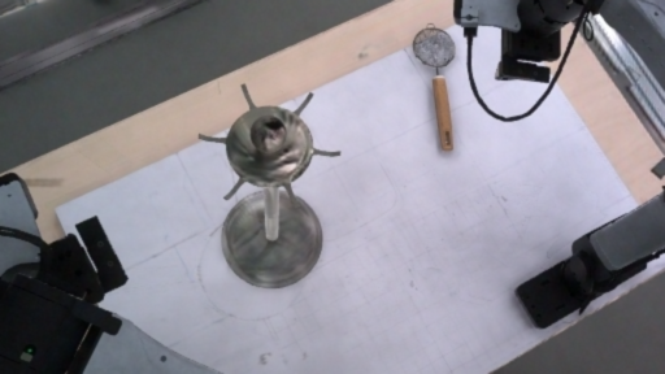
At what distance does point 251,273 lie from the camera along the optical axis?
1024mm

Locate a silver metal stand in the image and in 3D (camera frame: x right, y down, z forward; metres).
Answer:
[263, 255], at (-0.100, 0.098, 1.022)

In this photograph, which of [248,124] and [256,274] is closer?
[248,124]

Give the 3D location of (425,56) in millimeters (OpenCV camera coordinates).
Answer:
(151, -212, 1156)

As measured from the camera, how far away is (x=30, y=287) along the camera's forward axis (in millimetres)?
448

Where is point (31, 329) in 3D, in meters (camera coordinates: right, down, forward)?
(-0.186, 0.088, 0.440)

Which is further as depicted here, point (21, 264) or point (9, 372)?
point (21, 264)

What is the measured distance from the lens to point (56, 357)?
1.471 ft

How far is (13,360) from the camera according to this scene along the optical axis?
1.427ft

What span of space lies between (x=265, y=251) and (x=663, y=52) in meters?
0.582

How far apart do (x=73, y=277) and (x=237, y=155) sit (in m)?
0.181

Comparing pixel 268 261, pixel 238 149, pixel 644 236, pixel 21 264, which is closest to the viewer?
pixel 21 264

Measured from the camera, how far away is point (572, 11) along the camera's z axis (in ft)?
2.546

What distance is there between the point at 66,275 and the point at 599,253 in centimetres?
63.9

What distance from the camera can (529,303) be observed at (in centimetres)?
102.8

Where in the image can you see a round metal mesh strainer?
(440,116)

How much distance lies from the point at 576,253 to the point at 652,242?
14.6cm

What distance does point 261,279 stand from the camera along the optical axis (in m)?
1.025

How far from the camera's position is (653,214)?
780mm
